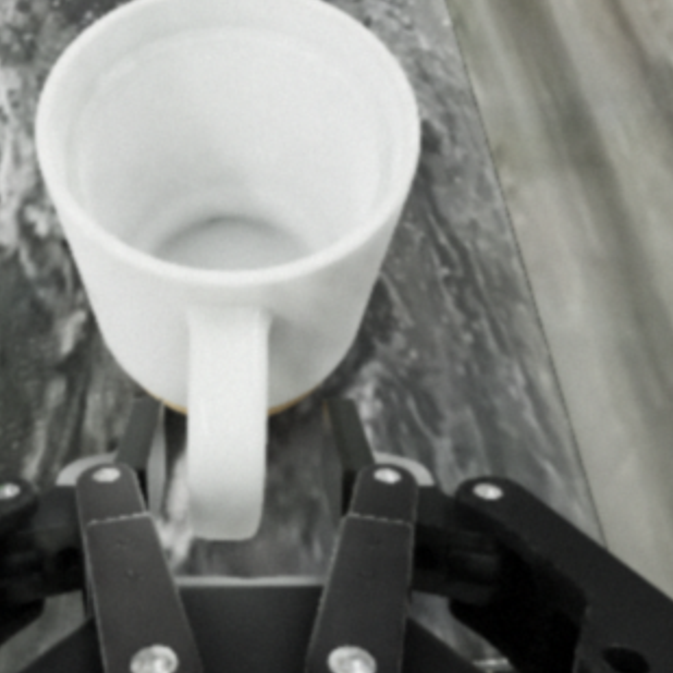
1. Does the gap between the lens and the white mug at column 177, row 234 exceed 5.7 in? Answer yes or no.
Yes
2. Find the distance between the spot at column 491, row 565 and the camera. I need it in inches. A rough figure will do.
Approximately 6 in
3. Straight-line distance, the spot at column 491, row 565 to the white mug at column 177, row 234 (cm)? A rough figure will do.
Approximately 16 cm
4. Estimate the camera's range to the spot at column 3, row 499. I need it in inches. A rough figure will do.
Approximately 6 in
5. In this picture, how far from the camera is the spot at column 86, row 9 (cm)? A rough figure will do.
Approximately 33 cm
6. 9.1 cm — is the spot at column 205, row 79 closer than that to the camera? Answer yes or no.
No
